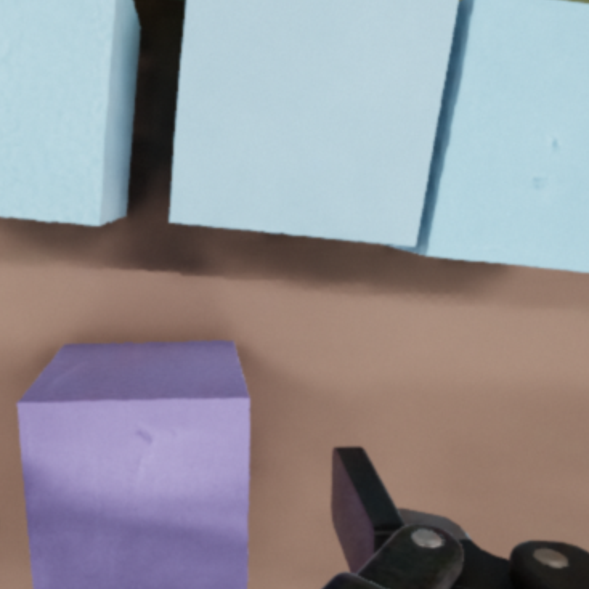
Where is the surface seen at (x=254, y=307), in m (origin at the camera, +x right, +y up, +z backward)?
(-0.016, -0.005, -0.210)

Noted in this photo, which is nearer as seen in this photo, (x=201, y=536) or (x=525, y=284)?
(x=201, y=536)

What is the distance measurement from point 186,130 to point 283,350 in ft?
0.319

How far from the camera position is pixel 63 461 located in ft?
0.479

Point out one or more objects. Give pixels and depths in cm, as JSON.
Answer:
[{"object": "purple block", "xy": [175, 507], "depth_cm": 15.3}]

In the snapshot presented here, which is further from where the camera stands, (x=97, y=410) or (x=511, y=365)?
(x=511, y=365)

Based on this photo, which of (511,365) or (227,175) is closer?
(227,175)

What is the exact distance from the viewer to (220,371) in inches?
6.81

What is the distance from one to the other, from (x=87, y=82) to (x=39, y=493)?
0.103 meters

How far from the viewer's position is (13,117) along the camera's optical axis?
5.13 inches

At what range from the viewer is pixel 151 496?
0.152 m

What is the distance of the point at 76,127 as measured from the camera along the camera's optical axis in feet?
0.437

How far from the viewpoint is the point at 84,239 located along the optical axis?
19.6cm

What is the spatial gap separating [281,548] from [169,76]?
0.175 m

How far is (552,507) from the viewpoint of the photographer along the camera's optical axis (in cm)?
24.3

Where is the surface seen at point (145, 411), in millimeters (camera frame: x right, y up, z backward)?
(-39, -30, -148)

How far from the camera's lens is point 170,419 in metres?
0.149

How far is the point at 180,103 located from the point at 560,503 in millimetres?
205
